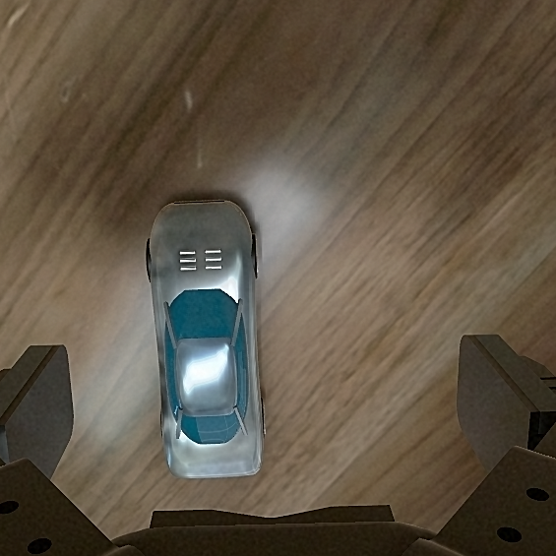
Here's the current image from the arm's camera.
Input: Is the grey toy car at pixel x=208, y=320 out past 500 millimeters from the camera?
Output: No.
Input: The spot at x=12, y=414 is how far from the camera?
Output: 112 millimeters.
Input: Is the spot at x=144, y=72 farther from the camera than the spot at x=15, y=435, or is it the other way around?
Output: The spot at x=144, y=72.
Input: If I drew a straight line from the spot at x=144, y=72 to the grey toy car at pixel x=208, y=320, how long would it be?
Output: 74 millimeters.
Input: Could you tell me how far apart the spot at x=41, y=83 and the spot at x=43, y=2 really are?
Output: 22 millimeters.
